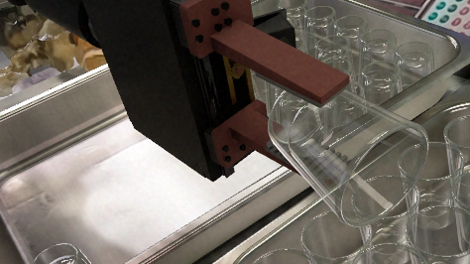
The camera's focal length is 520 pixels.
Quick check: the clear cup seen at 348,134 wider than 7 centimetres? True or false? False.
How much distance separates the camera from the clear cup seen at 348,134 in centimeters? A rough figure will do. 21 centimetres, roughly.
